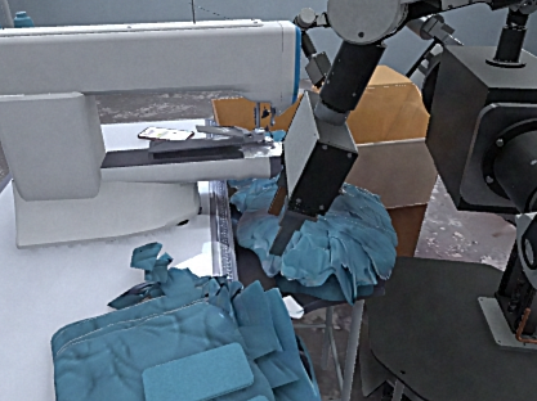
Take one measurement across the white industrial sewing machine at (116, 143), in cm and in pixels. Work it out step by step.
Actual size: about 39.2 cm
Endpoints: (101, 25), (129, 237)
Size in the image = sqrt((129 - 101)^2 + (237 - 25)^2) = 214 px
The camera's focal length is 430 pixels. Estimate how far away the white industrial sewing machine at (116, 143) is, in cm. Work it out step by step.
Distance = focal length * actual size / size in the image = 430 * 39.2 / 214 = 78.8 cm
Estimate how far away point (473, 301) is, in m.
1.244
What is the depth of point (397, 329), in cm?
115.9
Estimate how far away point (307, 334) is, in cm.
154.6
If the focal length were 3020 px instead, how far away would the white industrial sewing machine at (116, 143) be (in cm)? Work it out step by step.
Distance = focal length * actual size / size in the image = 3020 * 39.2 / 214 = 553.2 cm
